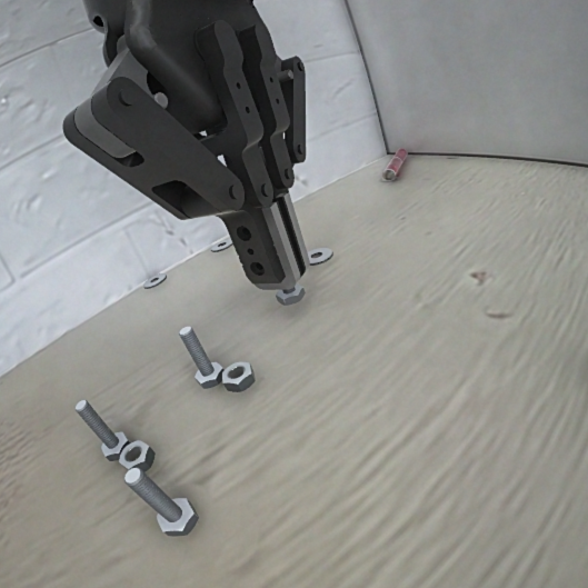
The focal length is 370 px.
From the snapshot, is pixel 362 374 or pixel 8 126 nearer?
pixel 362 374

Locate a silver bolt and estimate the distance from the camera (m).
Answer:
(181, 518), 0.090 m

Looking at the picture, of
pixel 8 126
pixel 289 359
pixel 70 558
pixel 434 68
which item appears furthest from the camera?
pixel 434 68

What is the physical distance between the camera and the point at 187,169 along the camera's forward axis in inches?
3.76

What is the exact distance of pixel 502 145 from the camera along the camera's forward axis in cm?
28.5

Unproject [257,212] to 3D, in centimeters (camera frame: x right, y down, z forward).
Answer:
(-1.4, -3.0, 13.5)

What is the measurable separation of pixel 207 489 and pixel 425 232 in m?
0.180

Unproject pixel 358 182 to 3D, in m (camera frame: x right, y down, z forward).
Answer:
(0.063, -0.107, 0.340)

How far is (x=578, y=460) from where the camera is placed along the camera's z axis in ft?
0.233

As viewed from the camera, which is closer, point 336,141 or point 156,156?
point 156,156

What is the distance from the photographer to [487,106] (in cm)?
27.5

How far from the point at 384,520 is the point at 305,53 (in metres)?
0.377

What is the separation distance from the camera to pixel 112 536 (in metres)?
0.091

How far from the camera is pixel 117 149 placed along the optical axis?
0.286ft

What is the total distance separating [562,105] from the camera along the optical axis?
21.5 centimetres

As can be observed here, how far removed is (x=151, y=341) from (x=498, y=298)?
177 millimetres

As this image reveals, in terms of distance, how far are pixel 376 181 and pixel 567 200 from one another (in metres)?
0.178

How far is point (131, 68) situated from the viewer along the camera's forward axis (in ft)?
0.272
